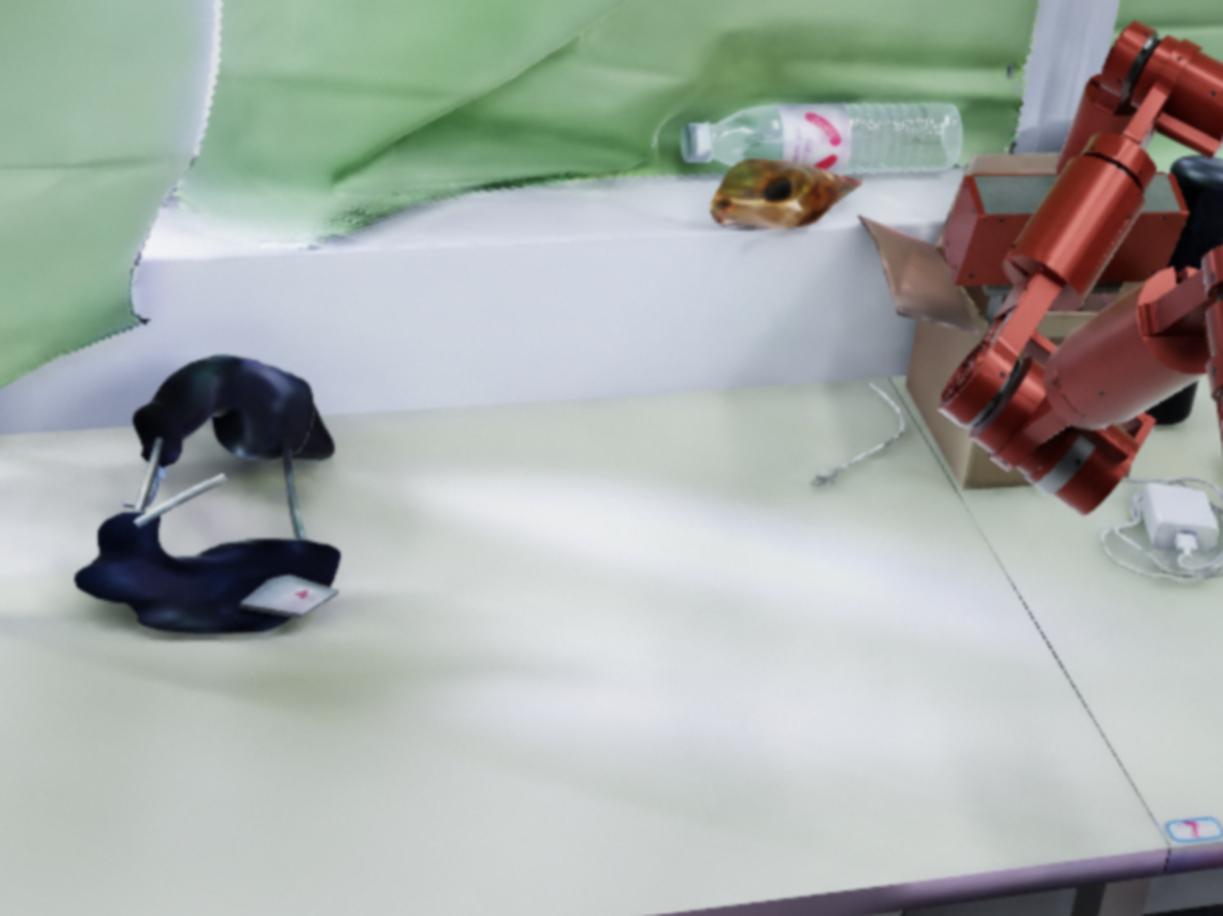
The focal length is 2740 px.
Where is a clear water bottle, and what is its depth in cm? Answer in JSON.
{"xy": [908, 124], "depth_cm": 221.3}
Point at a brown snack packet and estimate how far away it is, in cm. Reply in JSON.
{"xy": [795, 196], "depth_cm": 214.3}
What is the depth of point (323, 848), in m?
1.714
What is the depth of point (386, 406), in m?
2.136
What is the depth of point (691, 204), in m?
2.169
